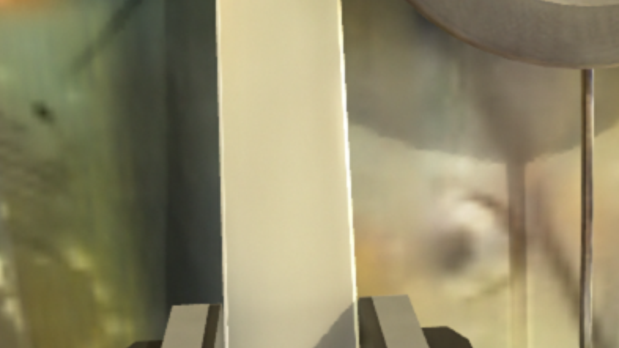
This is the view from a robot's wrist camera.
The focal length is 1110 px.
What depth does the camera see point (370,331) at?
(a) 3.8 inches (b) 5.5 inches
b
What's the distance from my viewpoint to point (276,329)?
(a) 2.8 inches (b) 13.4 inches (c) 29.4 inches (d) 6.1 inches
d
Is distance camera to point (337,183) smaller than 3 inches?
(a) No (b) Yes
a
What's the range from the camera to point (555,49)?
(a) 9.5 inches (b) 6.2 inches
a
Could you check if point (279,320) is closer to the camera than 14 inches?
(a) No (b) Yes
b
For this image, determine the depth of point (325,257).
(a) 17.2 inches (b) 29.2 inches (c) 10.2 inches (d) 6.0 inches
d
